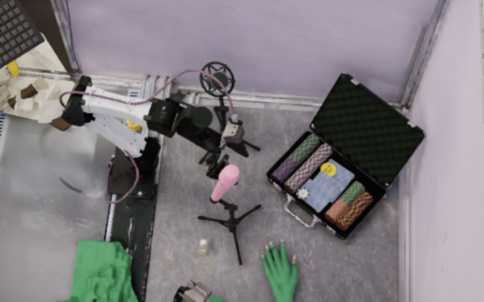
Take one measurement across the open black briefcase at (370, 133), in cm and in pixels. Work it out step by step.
Physical span ≈ 30.1 cm
Edge pixels: (325, 99), (407, 161)
Span in the image = √((407 − 325)² + (161 − 99)²) = 103 px
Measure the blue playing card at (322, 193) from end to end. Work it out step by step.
Physical span ≈ 8.8 cm
Edge pixels: (311, 206), (330, 184)
Span in the image = √((330 − 311)² + (206 − 184)²) = 29 px
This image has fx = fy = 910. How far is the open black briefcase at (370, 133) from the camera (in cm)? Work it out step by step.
Depth = focal length × physical span ÷ span in the image = 910 × 30.1 ÷ 103 = 265.9 cm
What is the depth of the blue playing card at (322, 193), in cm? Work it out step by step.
Depth = focal length × physical span ÷ span in the image = 910 × 8.8 ÷ 29 = 276.1 cm
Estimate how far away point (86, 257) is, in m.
2.560
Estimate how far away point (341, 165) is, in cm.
270.4
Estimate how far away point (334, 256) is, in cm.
259.3
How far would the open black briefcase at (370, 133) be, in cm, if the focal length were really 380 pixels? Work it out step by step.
Depth = focal length × physical span ÷ span in the image = 380 × 30.1 ÷ 103 = 111.0 cm
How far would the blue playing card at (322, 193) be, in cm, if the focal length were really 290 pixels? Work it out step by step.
Depth = focal length × physical span ÷ span in the image = 290 × 8.8 ÷ 29 = 88.0 cm
